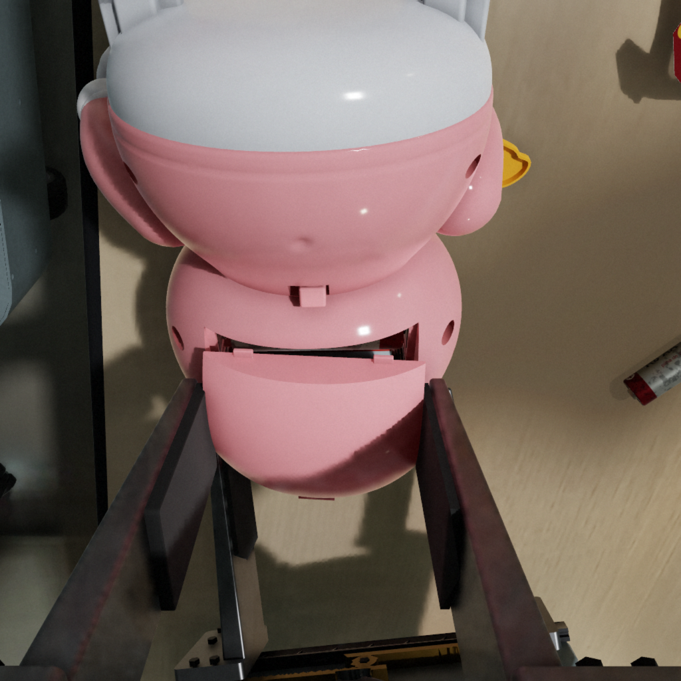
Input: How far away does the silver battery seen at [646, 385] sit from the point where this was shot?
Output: 27.1 cm.
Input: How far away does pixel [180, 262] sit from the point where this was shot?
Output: 18.3 cm.
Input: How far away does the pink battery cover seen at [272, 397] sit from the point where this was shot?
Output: 15.7 cm.
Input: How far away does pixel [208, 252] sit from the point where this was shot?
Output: 14.1 cm.
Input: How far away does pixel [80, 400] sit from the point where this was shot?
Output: 113.7 cm.
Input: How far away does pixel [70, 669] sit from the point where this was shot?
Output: 9.1 cm.
